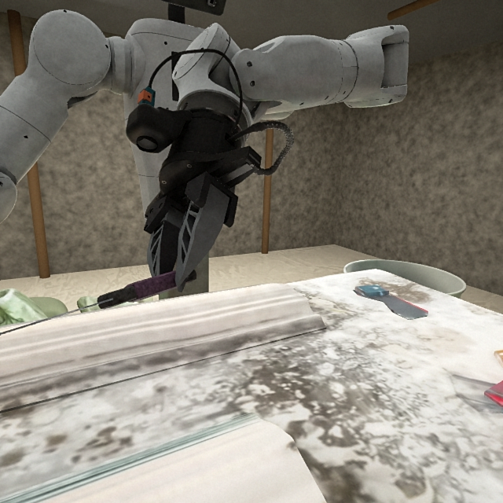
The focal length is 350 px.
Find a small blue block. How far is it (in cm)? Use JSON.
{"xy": [371, 291], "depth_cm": 54.3}
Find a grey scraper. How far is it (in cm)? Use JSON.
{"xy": [413, 310], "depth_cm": 49.7}
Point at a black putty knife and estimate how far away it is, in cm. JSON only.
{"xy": [158, 284], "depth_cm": 26.0}
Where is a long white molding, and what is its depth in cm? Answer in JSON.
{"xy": [176, 342], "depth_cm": 36.9}
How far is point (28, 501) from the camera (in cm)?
20.1
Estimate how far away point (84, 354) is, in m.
0.332
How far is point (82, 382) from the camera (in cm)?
30.8
